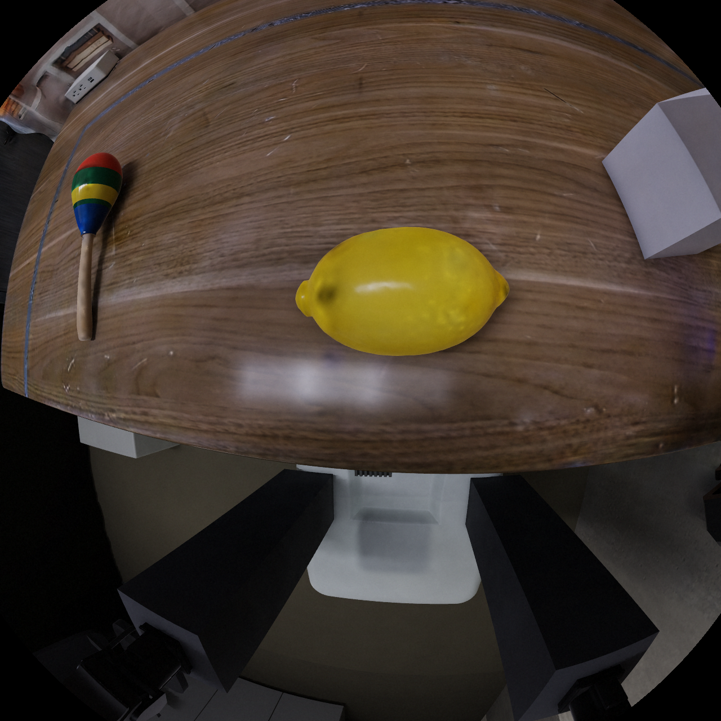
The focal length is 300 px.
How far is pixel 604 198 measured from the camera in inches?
5.46

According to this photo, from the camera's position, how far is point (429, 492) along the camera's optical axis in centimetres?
75.1

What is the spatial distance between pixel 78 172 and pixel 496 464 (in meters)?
0.417

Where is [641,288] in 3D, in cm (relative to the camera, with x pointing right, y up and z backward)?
(18.4, 4.7, -13.4)

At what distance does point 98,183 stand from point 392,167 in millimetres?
267

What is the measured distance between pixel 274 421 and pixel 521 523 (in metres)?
0.507

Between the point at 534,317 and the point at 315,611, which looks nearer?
the point at 534,317

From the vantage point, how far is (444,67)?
15.8 cm

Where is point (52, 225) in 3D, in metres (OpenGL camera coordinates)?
(-0.458, 0.201, -0.248)

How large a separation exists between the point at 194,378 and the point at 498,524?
532mm

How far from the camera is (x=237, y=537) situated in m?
0.418

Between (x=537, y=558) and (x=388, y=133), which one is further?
(x=537, y=558)

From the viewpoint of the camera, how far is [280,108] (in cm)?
18.0

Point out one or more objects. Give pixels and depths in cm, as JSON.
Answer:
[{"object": "multicoloured maraca", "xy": [98, 189], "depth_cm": 17.4}, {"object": "yellow lemon", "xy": [440, 283], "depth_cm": 10.4}]

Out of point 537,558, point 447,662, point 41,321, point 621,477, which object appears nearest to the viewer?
point 41,321

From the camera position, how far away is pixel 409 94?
0.163 meters

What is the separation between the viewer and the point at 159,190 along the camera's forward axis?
0.654 ft

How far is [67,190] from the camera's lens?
9.66 inches
